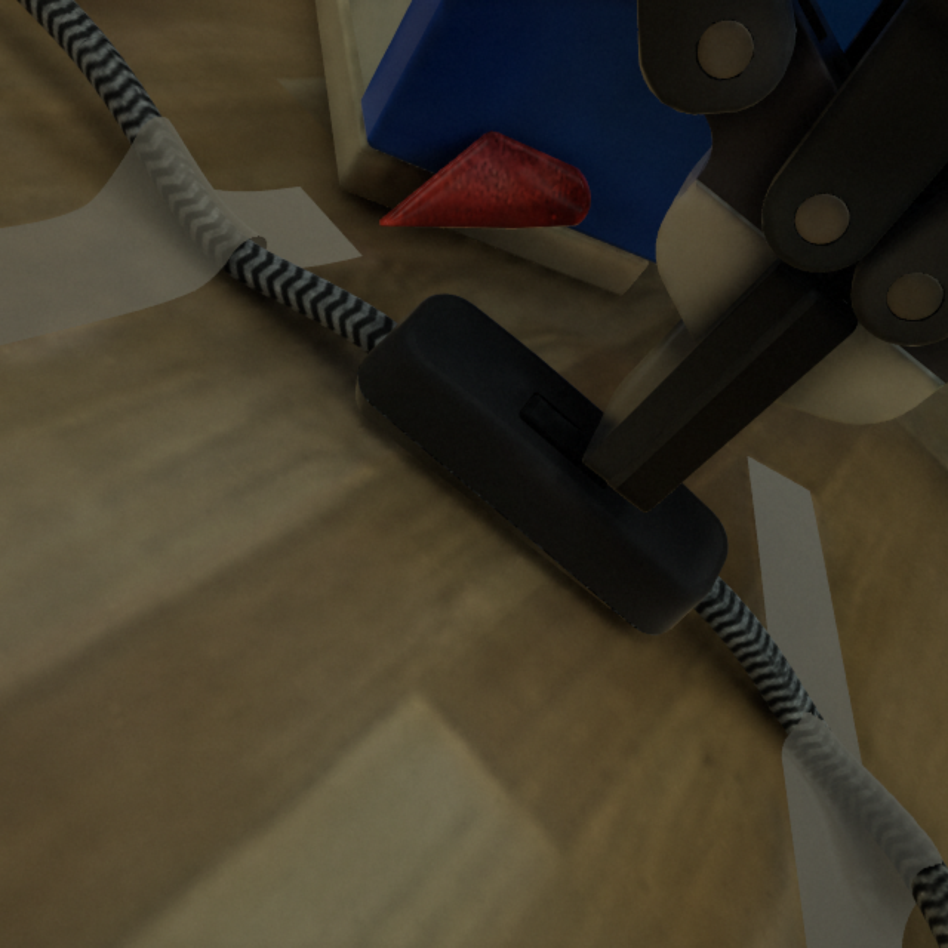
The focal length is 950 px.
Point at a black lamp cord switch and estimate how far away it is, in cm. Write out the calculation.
Location: (430, 405)
Opposite edges: (386, 336), (710, 588)
Span in the image = sqrt((710 - 386)^2 + (588 - 336)^2) = 410 px
Real span ≈ 5.9 cm
Distance from the camera = focal length * real span / span in the image = 950 * 5.9 / 410 = 13.7 cm
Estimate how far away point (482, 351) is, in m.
0.14
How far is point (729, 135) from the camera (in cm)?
9.8
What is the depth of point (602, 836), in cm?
12.0
